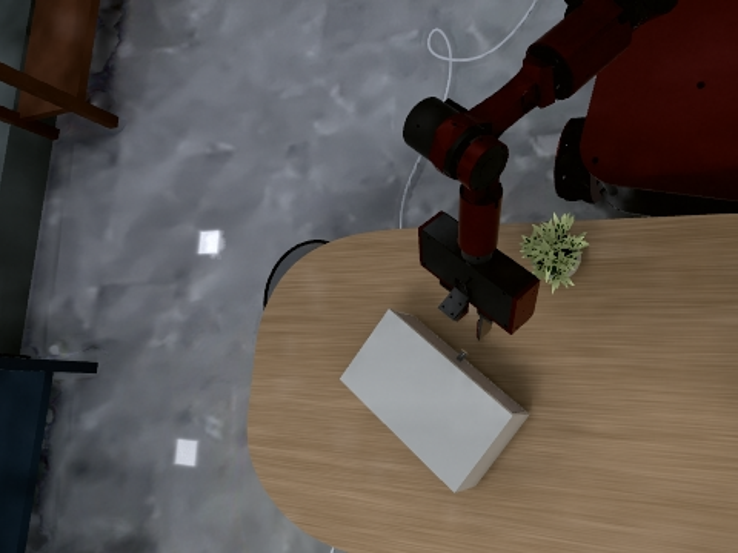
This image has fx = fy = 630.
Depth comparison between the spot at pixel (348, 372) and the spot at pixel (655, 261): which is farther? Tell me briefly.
The spot at pixel (348, 372) is the farther one.
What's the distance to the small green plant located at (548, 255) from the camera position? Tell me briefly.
Around 84.7 cm.
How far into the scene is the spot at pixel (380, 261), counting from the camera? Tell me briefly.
It's 106.3 cm away.
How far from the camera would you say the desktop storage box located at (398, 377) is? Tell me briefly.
91.7 cm from the camera.
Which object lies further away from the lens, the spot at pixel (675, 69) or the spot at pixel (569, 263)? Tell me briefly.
Probably the spot at pixel (675, 69).
